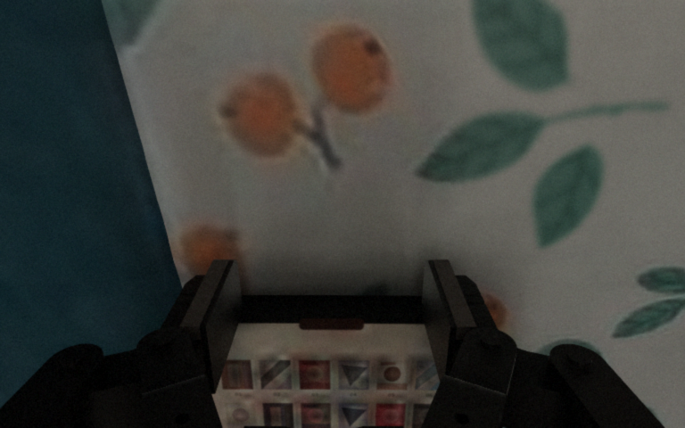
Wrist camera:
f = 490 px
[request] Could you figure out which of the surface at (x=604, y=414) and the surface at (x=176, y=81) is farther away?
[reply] surface at (x=176, y=81)
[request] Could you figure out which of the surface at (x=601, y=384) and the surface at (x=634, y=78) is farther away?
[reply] surface at (x=634, y=78)
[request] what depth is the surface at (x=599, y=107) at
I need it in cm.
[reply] 14.4
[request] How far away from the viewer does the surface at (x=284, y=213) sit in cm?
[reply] 16.1
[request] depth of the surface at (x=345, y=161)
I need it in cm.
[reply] 15.3
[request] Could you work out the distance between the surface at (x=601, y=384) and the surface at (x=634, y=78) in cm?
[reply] 8.9
